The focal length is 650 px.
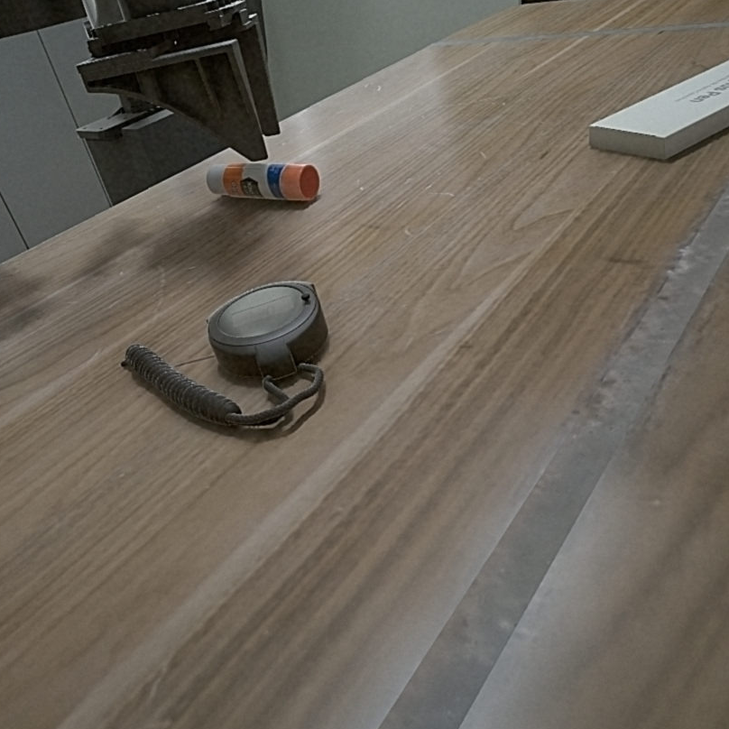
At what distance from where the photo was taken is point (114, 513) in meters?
0.26

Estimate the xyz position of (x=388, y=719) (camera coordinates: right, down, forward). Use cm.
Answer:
(0.6, 9.3, 17.6)

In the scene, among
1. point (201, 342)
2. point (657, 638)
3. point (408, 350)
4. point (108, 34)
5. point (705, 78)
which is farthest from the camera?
point (705, 78)

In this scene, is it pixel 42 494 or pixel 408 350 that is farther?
pixel 408 350

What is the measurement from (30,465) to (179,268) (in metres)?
0.18

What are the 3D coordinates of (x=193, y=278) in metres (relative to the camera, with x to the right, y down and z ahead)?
(-0.111, -0.056, 0.419)

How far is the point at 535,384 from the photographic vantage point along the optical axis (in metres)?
0.27

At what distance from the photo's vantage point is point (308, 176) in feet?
1.62

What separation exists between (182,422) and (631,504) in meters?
0.19

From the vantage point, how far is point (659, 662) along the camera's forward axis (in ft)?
0.58

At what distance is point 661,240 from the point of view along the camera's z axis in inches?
13.72

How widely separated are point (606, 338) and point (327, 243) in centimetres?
19.8

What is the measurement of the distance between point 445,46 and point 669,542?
799 millimetres

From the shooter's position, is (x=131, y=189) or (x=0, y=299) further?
(x=131, y=189)

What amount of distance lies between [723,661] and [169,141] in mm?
859

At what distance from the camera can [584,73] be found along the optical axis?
2.050 feet

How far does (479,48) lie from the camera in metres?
0.80

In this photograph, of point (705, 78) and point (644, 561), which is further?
point (705, 78)

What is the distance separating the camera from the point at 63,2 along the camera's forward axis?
43.4 centimetres

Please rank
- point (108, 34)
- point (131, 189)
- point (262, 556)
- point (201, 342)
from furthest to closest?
point (131, 189) → point (108, 34) → point (201, 342) → point (262, 556)

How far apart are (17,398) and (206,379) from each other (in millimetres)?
107

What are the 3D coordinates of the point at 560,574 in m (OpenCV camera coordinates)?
(0.059, 0.063, 0.202)

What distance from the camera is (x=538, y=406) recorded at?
26.3cm
